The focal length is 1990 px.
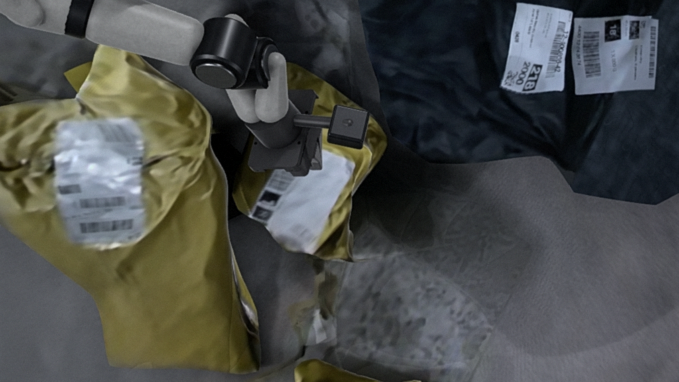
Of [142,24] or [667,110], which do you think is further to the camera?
[667,110]

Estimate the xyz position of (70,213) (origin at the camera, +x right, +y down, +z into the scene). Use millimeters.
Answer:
(-321, 27, 2375)

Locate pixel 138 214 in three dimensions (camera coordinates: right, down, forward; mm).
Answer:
(-240, 28, 2383)

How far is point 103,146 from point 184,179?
0.104m

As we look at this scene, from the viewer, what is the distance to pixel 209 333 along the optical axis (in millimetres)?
2449

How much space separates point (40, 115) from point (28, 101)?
23 mm

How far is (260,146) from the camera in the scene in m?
2.303

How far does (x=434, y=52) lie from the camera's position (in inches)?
97.32

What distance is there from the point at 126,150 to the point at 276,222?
20.6 centimetres

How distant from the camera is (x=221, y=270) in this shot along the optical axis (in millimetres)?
2431

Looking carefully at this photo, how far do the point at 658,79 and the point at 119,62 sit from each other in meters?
0.653

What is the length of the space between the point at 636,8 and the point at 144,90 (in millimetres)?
602

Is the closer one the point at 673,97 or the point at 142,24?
the point at 142,24

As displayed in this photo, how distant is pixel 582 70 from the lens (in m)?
2.398

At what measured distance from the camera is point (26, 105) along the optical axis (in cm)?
236.9

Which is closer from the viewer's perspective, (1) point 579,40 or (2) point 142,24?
(2) point 142,24

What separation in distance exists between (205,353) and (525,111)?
0.493m

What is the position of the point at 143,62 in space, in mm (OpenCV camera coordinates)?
(-239, -157, 2429)

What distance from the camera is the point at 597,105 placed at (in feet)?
7.867

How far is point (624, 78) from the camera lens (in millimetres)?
2395

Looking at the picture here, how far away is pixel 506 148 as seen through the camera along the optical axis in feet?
8.003
